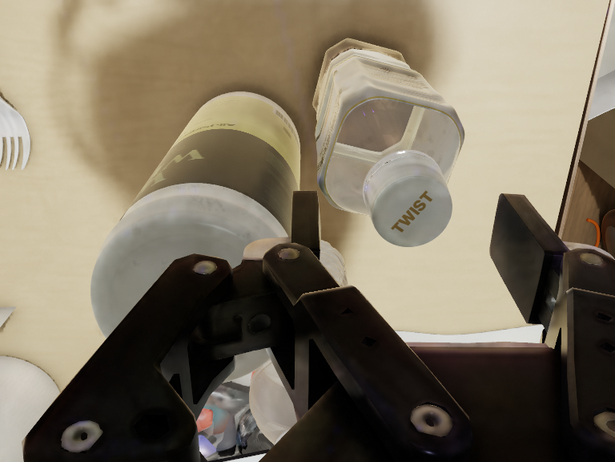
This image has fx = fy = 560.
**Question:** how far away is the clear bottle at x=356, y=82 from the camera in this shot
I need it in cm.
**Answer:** 25.7 centimetres

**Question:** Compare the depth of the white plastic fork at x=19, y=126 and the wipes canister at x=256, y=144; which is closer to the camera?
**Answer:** the wipes canister

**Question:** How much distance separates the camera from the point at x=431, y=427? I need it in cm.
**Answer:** 7.5 centimetres

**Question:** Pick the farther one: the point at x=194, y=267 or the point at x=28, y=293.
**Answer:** the point at x=28, y=293

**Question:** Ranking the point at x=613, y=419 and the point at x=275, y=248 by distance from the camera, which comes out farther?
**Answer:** the point at x=275, y=248

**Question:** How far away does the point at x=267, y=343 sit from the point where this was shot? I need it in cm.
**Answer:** 12.8 centimetres

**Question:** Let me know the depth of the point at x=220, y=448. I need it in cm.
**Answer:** 52.2 centimetres

